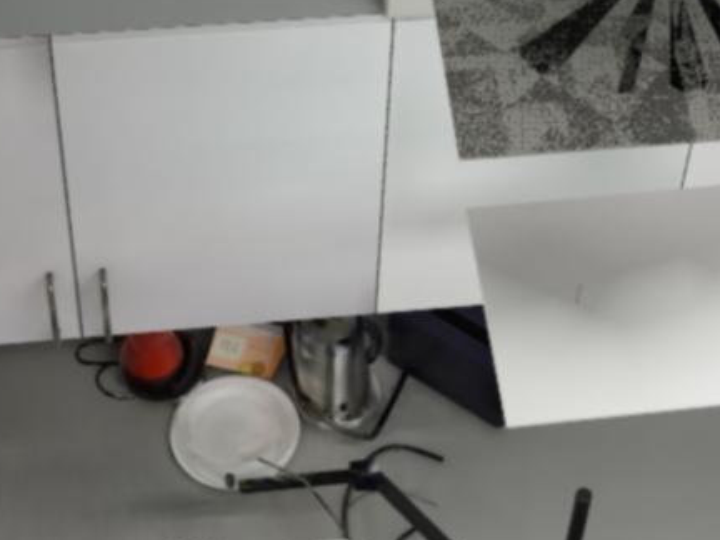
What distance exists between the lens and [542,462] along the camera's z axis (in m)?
4.619

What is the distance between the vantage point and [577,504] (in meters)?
3.689

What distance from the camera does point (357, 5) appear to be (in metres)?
3.587

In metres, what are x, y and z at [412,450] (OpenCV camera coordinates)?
(0.097, 0.330, 4.618)

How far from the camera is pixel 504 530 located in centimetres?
453.9

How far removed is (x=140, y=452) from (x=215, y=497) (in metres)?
0.166

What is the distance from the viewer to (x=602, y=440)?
4.647 meters

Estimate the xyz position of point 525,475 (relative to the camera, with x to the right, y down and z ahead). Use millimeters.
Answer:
(303, 376, 4602)

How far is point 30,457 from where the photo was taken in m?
4.599

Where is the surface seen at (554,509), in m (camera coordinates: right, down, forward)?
(0.352, 0.433, 4.566)

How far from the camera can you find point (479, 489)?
180.51 inches

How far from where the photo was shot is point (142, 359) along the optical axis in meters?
4.595

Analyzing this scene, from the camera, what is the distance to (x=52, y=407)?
465.8cm
